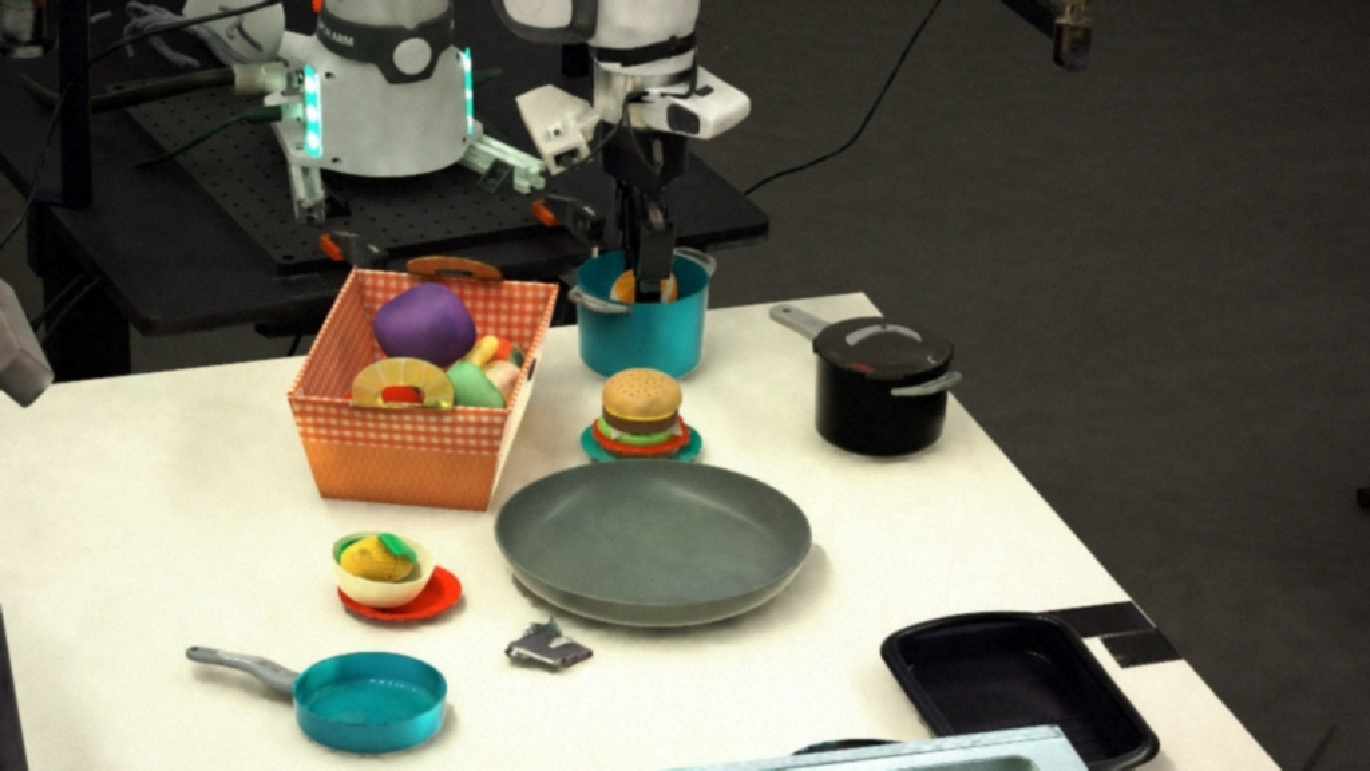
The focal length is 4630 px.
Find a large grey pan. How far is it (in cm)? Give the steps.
Position in the image: (684, 553)
Edges: (496, 542), (810, 542)
Span in pixels = 810 - 496 = 314 px
Physical span ≈ 24.7 cm
Depth = focal length · physical span / span in pixels = 4630 · 24.7 / 314 = 364.2 cm
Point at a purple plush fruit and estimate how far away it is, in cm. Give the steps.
Position in the image: (422, 316)
Edges: (382, 350), (466, 308)
Span in pixels = √((466 - 382)² + (350 - 308)²) = 94 px
Physical span ≈ 7.7 cm
Depth = focal length · physical span / span in pixels = 4630 · 7.7 / 94 = 379.3 cm
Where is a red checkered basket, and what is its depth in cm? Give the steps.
Position in the image: (359, 461)
Edges: (307, 355), (522, 413)
Span in pixels = √((522 - 307)² + (413 - 355)²) = 223 px
Physical span ≈ 18.1 cm
Depth = focal length · physical span / span in pixels = 4630 · 18.1 / 223 = 375.8 cm
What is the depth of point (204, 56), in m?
4.508
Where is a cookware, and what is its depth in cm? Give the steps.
Position in the image: (871, 333)
Edges: (816, 339), (951, 352)
Span in pixels = √((951 - 816)² + (352 - 339)²) = 136 px
Physical span ≈ 11.2 cm
Depth = focal length · physical span / span in pixels = 4630 · 11.2 / 136 = 381.3 cm
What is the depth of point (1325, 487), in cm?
553.3
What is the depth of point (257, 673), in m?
3.435
